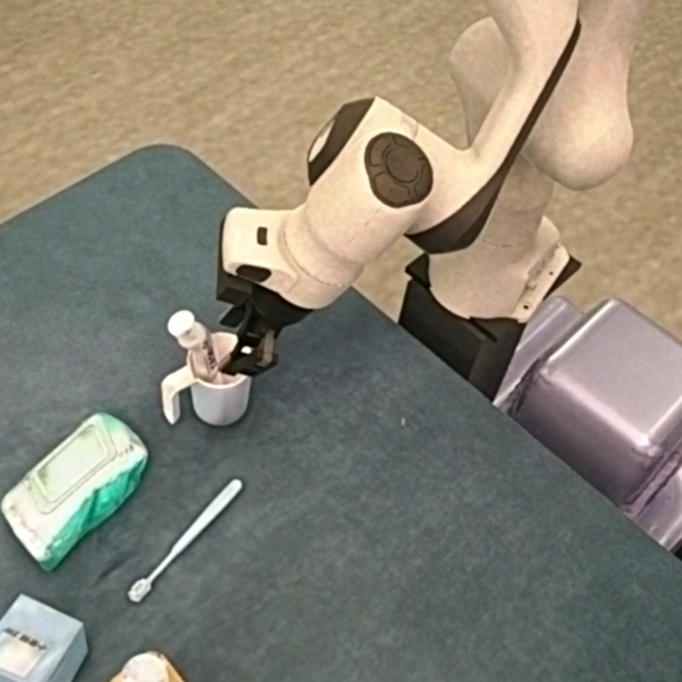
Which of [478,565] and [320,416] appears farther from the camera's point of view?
[320,416]

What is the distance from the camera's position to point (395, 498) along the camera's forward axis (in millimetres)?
1173

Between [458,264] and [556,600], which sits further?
[458,264]

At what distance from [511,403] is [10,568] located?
746mm

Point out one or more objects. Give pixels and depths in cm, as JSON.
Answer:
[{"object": "light blue cup", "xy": [228, 406], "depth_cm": 116.3}, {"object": "light blue toothbrush", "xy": [231, 489], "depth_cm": 114.8}, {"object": "small blue box", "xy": [38, 657], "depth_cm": 94.0}]

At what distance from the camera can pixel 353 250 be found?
83.2cm

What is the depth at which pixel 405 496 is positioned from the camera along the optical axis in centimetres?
117.6

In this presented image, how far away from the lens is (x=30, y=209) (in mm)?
1382

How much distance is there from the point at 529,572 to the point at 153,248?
0.68 metres

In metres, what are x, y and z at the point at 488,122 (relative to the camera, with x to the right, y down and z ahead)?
(0.140, -0.207, 0.904)

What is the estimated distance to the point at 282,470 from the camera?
117.9cm

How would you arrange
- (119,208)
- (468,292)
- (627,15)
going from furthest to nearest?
(119,208) > (468,292) > (627,15)

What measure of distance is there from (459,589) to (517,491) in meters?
0.15

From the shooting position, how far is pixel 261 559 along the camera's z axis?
1110mm

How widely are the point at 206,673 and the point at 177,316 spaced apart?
0.39 m

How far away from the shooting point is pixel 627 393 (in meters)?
1.30

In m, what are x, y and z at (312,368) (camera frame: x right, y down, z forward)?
(-0.038, 0.036, 1.271)

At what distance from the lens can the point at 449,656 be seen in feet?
3.50
